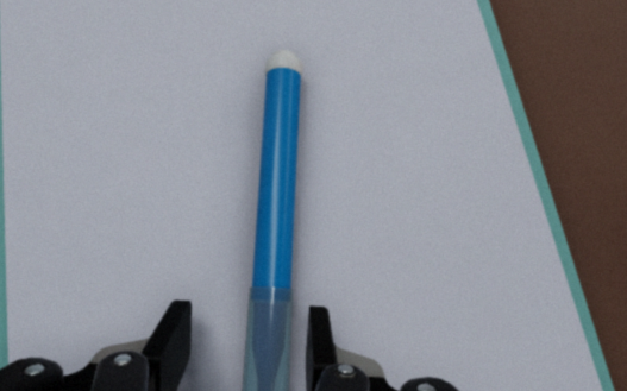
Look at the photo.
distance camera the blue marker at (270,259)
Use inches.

6.6 inches.

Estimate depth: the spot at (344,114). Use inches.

7.9 inches.

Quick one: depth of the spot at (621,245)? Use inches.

7.9 inches.

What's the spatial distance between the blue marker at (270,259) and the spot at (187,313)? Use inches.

1.3 inches.

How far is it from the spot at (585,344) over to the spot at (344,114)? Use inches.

5.0 inches.

